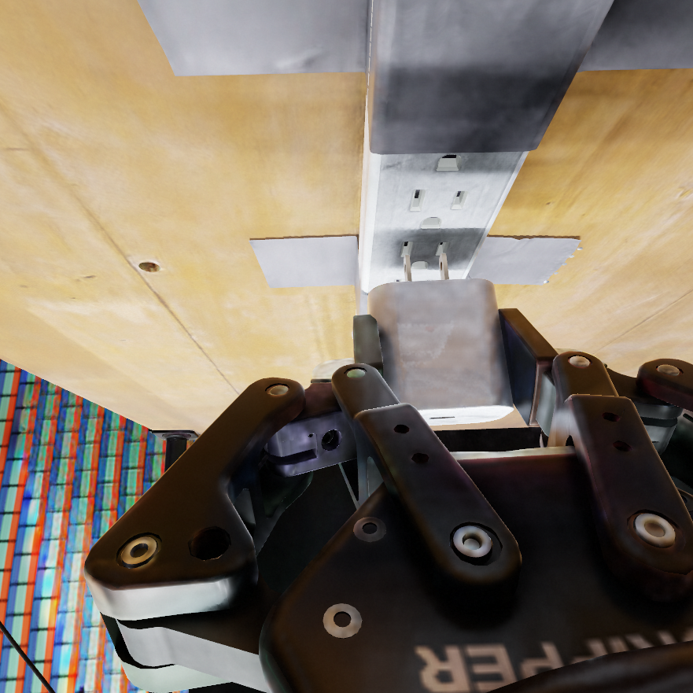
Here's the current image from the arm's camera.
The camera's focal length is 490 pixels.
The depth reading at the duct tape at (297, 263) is 236 mm.
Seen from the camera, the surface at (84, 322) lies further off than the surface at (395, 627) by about 235 mm.
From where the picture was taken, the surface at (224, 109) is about 148 mm away.
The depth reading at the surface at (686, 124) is 159 mm.
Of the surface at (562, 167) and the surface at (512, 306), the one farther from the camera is the surface at (512, 306).
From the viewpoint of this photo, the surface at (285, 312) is 295 mm away.
